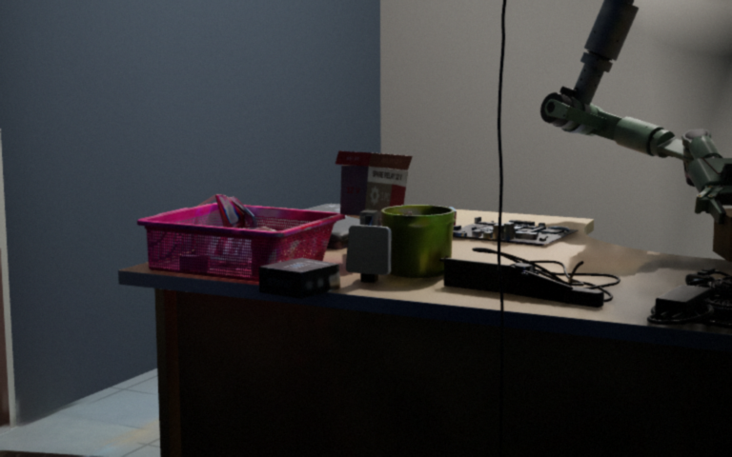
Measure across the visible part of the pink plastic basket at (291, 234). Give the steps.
Actual size ≈ 31.1 cm
Edge pixels: (146, 235), (325, 249)
Size in pixels = √((325 − 146)² + (249 − 235)²) = 180 px
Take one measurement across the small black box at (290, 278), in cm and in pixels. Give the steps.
Actual size ≈ 13.0 cm
Edge pixels: (259, 280), (340, 276)
Size in pixels = √((340 − 259)² + (280 − 276)²) = 81 px
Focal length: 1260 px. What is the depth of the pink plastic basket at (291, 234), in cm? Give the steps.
Depth = focal length × actual size ÷ size in pixels = 1260 × 31.1 ÷ 180 = 217.7 cm
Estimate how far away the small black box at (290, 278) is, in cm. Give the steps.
Depth = focal length × actual size ÷ size in pixels = 1260 × 13.0 ÷ 81 = 202.2 cm
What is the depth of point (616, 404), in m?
1.890
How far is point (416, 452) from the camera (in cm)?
206.5
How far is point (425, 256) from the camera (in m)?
2.089
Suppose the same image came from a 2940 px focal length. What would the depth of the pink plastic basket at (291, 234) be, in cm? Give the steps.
Depth = focal length × actual size ÷ size in pixels = 2940 × 31.1 ÷ 180 = 508.0 cm
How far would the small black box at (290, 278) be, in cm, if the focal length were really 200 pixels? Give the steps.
Depth = focal length × actual size ÷ size in pixels = 200 × 13.0 ÷ 81 = 32.1 cm
